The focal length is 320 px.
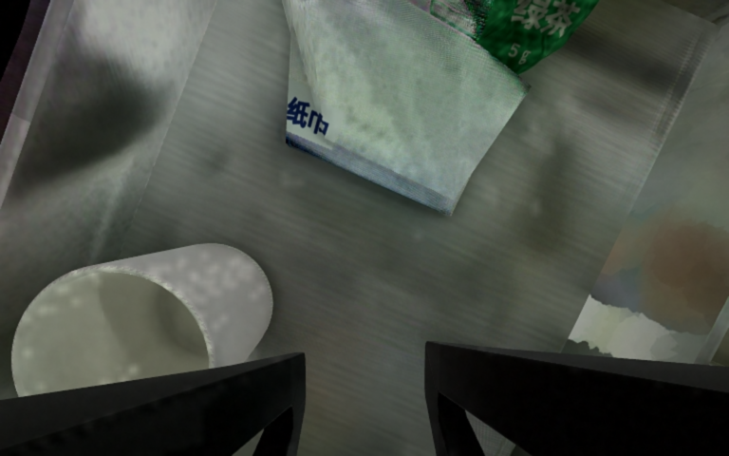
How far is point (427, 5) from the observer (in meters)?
0.173

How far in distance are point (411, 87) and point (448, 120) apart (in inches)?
1.12

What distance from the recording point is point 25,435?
19mm

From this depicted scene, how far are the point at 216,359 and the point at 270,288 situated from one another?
8.5 cm

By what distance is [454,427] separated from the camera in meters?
0.066

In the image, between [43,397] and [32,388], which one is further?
[32,388]

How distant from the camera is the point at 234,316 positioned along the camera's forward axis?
6.05 inches

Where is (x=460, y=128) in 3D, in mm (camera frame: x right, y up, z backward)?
(57, 59, -189)

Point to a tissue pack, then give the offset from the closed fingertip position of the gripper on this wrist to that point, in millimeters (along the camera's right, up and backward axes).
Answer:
(415, 94), offset (29, 114, -98)

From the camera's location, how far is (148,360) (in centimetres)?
19.0

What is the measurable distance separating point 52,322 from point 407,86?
20.6cm

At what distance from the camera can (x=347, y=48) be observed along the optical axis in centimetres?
17.6

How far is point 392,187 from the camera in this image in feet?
0.683

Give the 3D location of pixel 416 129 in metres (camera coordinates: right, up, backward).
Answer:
(0.031, 0.058, -0.190)

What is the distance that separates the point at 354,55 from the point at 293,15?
55 mm

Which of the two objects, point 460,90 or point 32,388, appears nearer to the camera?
point 32,388

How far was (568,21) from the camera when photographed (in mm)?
169
